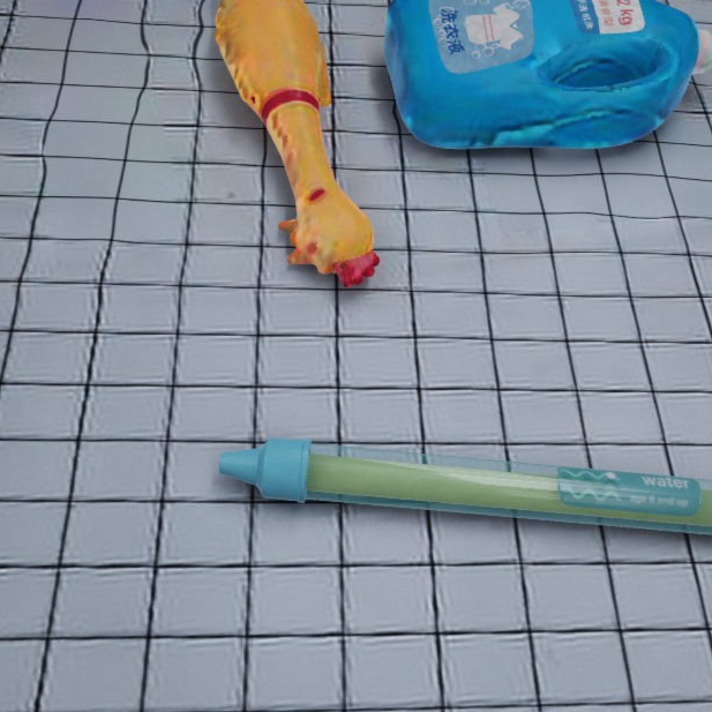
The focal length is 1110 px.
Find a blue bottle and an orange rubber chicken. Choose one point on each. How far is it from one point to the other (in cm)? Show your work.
Blue bottle: pixel (471, 96), depth ≈ 76.1 cm
Orange rubber chicken: pixel (264, 75), depth ≈ 76.2 cm
Gap across the image ≈ 14.3 cm
Depth gap = 76.2 − 76.1 = 0.1 cm
Straight-line distance = √(gap across the image² + depth gap²) = √(14.3² + 0.1²) = 14.3 cm
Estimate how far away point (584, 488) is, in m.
0.604
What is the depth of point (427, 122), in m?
0.779
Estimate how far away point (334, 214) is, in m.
0.694
